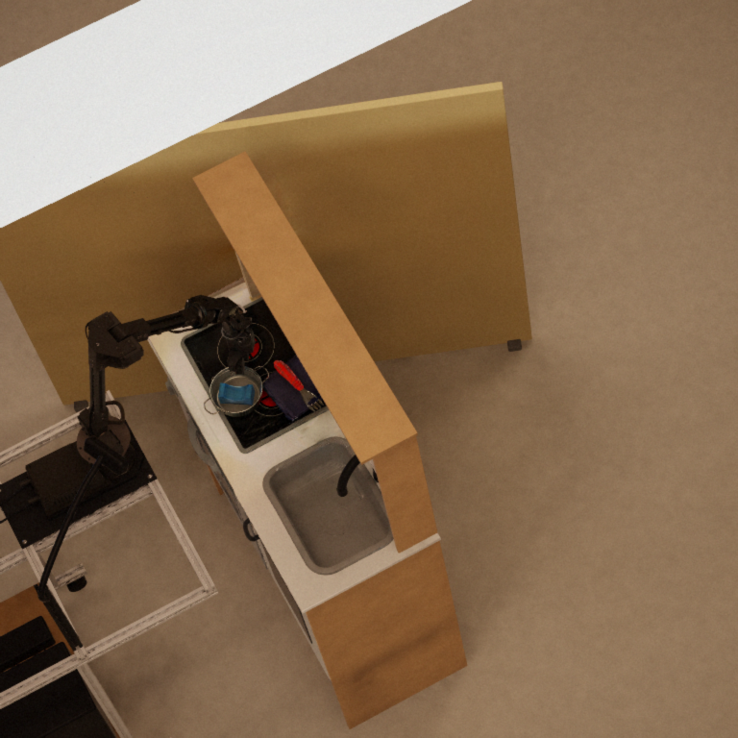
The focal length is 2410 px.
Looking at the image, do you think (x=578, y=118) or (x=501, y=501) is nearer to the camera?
(x=501, y=501)

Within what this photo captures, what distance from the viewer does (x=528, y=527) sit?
5055 mm

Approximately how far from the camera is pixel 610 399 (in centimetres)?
516.9

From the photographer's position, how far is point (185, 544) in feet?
14.41

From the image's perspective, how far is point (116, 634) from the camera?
4342 millimetres

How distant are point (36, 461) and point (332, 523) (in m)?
0.56

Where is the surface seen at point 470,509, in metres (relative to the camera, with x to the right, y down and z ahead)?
(0.214, 0.297, 5.088)

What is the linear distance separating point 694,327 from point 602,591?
0.65 metres

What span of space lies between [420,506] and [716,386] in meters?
1.17

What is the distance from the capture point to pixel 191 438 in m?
4.64

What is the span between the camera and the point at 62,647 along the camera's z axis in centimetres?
467.0

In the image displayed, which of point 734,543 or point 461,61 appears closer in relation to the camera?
point 734,543

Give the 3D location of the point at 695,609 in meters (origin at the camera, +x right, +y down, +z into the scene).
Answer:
(0.667, 0.492, 4.928)

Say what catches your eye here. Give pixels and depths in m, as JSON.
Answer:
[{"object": "purple folded cloth", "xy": [273, 383], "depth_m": 4.484}, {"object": "silver metal pot", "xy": [215, 383], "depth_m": 4.494}]

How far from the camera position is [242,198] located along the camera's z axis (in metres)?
4.19

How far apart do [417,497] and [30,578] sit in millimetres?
1275

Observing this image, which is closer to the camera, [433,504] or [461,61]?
[433,504]

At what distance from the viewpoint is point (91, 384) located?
424.2cm
